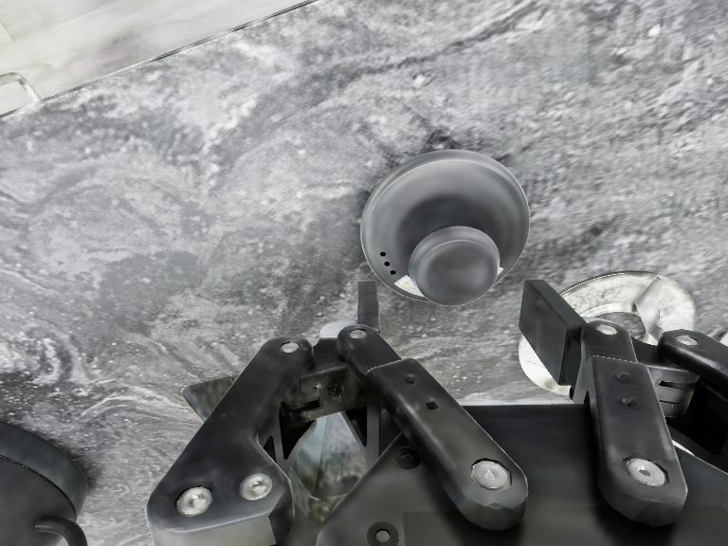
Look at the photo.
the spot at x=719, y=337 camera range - 0.263m.
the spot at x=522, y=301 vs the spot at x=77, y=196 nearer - The spot at x=522, y=301.
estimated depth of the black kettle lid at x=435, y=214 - 0.195m.
